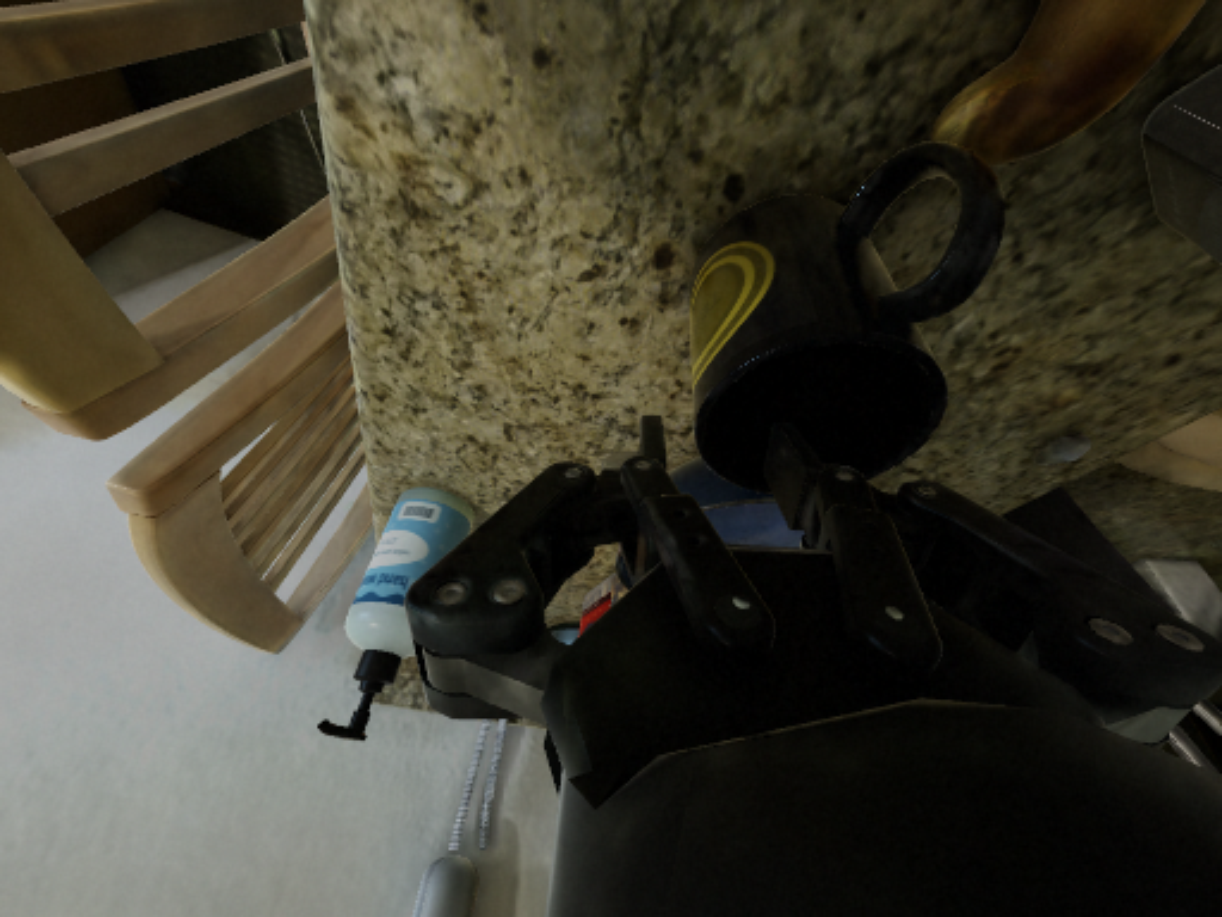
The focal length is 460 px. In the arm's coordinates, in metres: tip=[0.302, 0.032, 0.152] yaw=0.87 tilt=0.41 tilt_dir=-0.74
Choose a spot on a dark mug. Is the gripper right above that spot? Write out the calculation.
Dark mug: pixel (822, 371)
Going straight down, the gripper lands at: (702, 298)
Error right in the image ~ 0.061 m
Error up in the image ~ -0.022 m
Image right, in the arm's axes = (cos(yaw), sin(yaw)) = (cos(0.87), sin(0.87)) = (0.645, 0.764)
Image up, in the arm's axes = (-sin(yaw), cos(yaw)) = (-0.764, 0.645)
Move = error right * image right + error up * image up = 0.061 * (0.645, 0.764) + (-0.022) * (-0.764, 0.645) = (0.056, 0.032) m
Goal = tip + move = (0.302, 0.032) + (0.056, 0.032) = (0.358, 0.064) m
Length of the move = sqrt(0.056**2 + 0.032**2) = 0.064 m
Lined up (within 0.02 m)? 0.064 >= 0.02, so no
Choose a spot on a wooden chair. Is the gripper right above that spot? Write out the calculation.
Wooden chair: pixel (46, 309)
Going straight down, the gripper lands at: (702, 298)
Error right in the image ~ -0.318 m
Error up in the image ~ -0.005 m
Image right, in the arm's axes = (cos(yaw), sin(yaw)) = (cos(0.87), sin(0.87)) = (0.645, 0.764)
Image up, in the arm's axes = (-sin(yaw), cos(yaw)) = (-0.764, 0.645)
Move = error right * image right + error up * image up = -0.318 * (0.645, 0.764) + (-0.005) * (-0.764, 0.645) = (-0.201, -0.246) m
Goal = tip + move = (0.302, 0.032) + (-0.201, -0.246) = (0.101, -0.214) m
Length of the move = sqrt((-0.201)**2 + (-0.246)**2) = 0.318 m
Lined up (within 0.02 m)? 0.318 >= 0.02, so no
